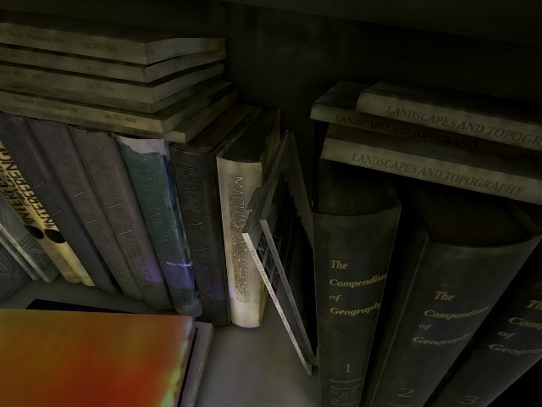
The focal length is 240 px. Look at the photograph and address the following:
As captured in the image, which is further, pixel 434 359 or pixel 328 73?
pixel 328 73

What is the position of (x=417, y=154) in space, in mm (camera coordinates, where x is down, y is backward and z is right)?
(-25, -122, 74)

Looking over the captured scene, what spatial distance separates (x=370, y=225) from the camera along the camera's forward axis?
0.11 m

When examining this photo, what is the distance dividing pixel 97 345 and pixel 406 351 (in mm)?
277

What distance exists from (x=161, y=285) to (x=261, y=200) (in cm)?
20.8

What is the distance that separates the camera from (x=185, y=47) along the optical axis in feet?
0.65

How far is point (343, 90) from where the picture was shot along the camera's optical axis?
0.21 m

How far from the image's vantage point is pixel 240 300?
29.7cm

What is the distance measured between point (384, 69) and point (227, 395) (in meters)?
0.41

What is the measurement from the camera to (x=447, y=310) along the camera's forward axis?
12.1 centimetres

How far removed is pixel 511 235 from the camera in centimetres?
10.2

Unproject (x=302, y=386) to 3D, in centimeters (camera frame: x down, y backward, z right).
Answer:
(22.0, -28.9, 3.8)

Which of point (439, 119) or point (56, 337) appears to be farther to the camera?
point (56, 337)

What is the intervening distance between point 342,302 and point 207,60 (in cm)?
25.6

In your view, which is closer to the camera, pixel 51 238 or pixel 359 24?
pixel 359 24

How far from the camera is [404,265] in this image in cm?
13.4

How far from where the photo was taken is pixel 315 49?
0.902 ft
